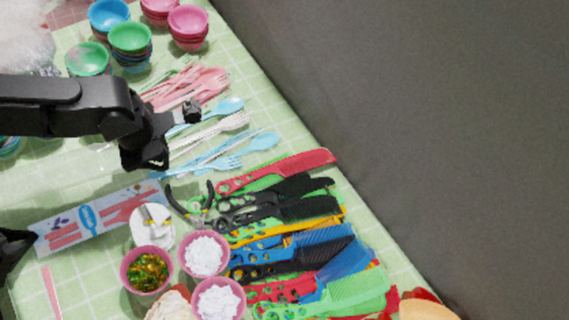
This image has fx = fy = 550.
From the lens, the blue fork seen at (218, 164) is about 0.935 meters away.
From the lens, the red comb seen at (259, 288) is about 0.815 meters away.
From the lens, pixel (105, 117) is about 0.717 meters away.
